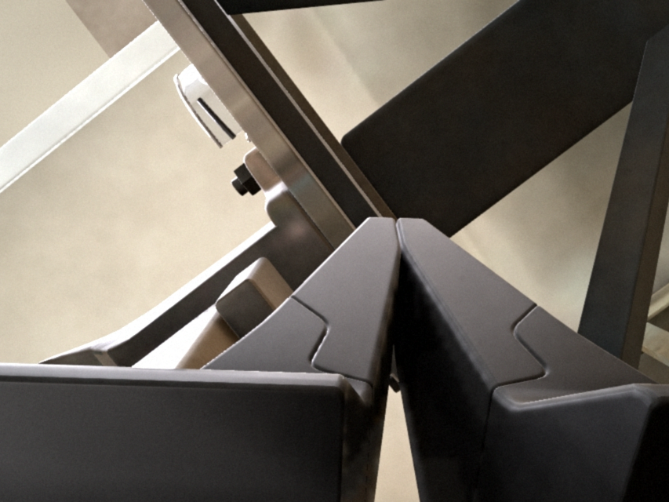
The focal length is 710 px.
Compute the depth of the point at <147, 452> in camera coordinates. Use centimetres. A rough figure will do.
About 4 cm.

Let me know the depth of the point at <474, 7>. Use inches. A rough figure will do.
About 39 in.

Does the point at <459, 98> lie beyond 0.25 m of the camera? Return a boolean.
True

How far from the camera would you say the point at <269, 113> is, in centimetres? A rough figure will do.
About 33 cm.

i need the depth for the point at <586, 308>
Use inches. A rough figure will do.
About 17 in.

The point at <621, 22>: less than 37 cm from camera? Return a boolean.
False

